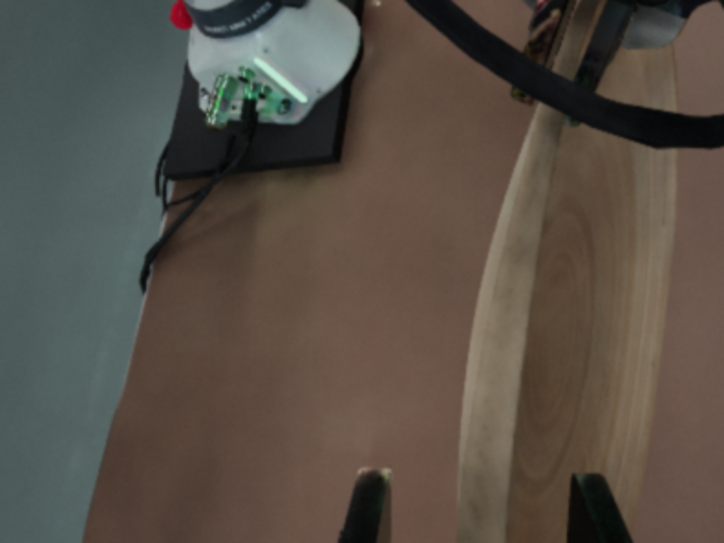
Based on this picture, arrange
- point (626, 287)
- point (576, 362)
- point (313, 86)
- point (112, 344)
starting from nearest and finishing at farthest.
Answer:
point (576, 362), point (626, 287), point (313, 86), point (112, 344)

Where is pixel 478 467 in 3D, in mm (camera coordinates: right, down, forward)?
(24, 41, 117)

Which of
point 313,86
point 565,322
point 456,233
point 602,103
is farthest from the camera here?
point 313,86

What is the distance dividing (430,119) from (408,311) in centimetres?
21.5

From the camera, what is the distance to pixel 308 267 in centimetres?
65.7

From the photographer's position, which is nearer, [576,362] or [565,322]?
[565,322]

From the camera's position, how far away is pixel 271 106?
2.339 feet

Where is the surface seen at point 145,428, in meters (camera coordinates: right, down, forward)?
(-0.243, 0.180, 0.702)

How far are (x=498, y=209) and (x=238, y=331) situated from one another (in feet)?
1.05

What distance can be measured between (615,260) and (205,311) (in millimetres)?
513

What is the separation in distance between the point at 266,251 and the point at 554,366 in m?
0.48

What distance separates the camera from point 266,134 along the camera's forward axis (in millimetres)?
717

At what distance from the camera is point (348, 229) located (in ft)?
2.12

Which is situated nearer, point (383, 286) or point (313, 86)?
point (383, 286)

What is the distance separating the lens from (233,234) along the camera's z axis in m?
0.73

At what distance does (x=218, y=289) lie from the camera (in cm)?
71.3

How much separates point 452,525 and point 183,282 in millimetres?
436

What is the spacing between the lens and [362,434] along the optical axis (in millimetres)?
562

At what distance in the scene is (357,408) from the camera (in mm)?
574

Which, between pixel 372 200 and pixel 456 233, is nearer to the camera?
pixel 456 233

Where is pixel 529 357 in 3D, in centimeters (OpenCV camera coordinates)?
(6.7, 3.4, 22.5)

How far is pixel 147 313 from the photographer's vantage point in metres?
0.76

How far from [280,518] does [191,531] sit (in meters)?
0.11
